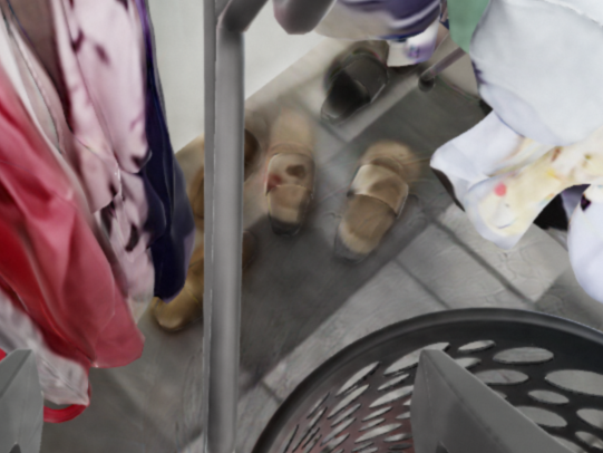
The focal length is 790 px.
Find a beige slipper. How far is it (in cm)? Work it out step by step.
Location: (360, 227)
Edges: (347, 200), (393, 223)
Size in pixels = sqrt((393 - 347)^2 + (223 - 200)^2) = 51 px
Actual size ≈ 8.3 cm
Distance = focal length * actual size / size in pixels = 790 * 8.3 / 51 = 128.6 cm
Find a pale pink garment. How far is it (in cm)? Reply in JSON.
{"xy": [54, 125], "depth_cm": 50.1}
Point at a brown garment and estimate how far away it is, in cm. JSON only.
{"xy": [29, 8], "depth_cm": 43.2}
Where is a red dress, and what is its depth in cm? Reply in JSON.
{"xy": [54, 292], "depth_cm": 58.7}
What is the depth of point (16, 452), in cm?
11.4
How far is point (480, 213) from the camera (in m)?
0.66
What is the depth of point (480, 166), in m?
0.65
